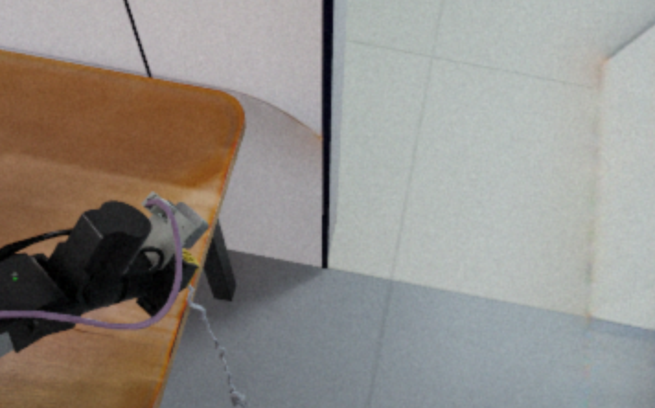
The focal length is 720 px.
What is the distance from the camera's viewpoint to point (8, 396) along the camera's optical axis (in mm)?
1088

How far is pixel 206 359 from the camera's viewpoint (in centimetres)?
187.3

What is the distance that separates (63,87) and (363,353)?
3.212ft

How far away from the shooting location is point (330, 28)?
1.151 m

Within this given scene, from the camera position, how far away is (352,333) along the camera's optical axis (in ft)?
6.254

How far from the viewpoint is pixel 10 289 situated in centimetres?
72.6

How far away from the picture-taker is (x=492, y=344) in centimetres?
189.2

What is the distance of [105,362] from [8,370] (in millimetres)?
138

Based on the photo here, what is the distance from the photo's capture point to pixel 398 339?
6.231 ft

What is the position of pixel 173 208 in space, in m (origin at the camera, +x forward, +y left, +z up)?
(0.863, 0.177, -0.006)

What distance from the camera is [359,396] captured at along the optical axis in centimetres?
182.8

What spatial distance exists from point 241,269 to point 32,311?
1.285 meters

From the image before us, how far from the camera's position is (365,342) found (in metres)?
1.894

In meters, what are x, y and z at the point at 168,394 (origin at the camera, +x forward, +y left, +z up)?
(1.830, 0.391, -0.474)

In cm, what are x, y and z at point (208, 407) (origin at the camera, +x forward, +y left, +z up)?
(181.5, 29.0, -50.5)
